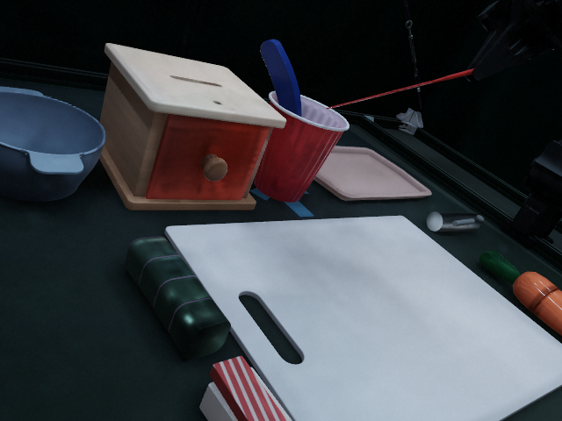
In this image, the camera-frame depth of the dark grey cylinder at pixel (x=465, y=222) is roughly 0.703 m.
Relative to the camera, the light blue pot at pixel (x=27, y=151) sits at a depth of 0.396 m.
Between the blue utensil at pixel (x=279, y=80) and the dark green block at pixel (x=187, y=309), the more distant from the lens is the blue utensil.
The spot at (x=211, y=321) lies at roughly 0.343 m from the camera.
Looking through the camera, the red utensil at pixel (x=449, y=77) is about 0.500 m away.
